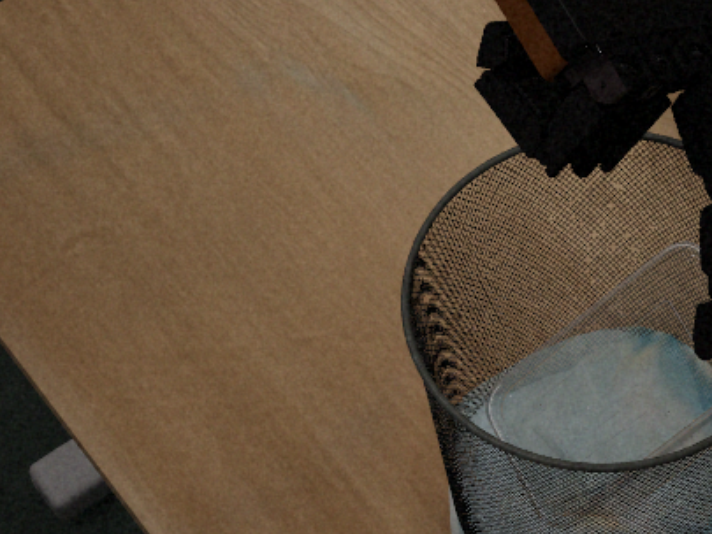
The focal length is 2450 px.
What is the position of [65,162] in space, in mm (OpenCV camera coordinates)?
(-216, -78, 1823)

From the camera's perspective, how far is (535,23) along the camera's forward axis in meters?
1.185

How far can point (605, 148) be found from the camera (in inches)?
47.76

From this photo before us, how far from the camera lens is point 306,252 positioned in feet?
5.759

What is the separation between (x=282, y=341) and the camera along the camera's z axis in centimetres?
171.5

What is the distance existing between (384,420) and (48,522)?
2.514 feet

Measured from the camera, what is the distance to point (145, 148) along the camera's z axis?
1823 millimetres

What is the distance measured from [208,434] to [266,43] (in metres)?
0.343

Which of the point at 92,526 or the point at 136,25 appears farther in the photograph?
the point at 92,526

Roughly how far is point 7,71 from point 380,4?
0.290m

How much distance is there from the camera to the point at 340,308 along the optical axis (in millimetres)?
1725

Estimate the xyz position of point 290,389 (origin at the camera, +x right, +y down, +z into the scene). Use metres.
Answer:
(-0.045, 0.085, 1.693)

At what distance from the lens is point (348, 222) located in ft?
5.793

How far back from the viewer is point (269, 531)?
1.633 meters

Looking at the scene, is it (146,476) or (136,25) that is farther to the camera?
(136,25)

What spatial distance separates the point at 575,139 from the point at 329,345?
54.9 centimetres

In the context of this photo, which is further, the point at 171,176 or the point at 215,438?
the point at 171,176
